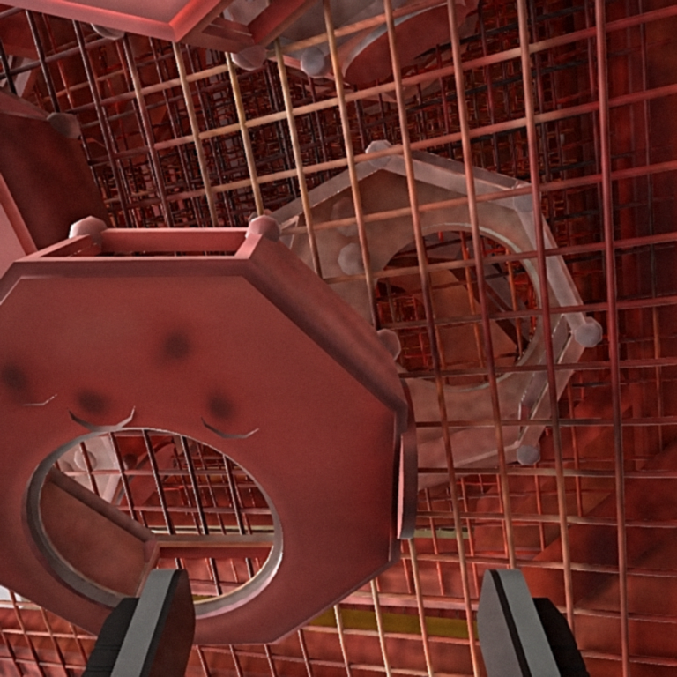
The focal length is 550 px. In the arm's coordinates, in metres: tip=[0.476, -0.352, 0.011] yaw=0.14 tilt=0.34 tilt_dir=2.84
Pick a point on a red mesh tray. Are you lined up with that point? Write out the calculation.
Red mesh tray: at (635, 527)
Where the gripper would land: (359, 542)
Gap right in the image: about 0.081 m
Gap up in the image: about -0.034 m (as if seen from straight overhead; perspective puts the point's pixel above the landing spot)
Image right, in the arm's axes = (cos(yaw), sin(yaw)) = (cos(0.14), sin(0.14)) = (0.990, 0.140)
Image up, in the arm's axes = (-sin(yaw), cos(yaw)) = (-0.140, 0.990)
Move = gap right * image right + gap up * image up = 0.081 * (0.990, 0.140) + (-0.034) * (-0.140, 0.990) = (0.085, -0.022) m
New position = tip + move = (0.476, -0.352) + (0.085, -0.022) = (0.561, -0.374) m
Length of the move = sqrt(0.085^2 + (-0.022)^2) = 0.088 m
Lined up (within 0.02 m)? 0.088 >= 0.02, so no
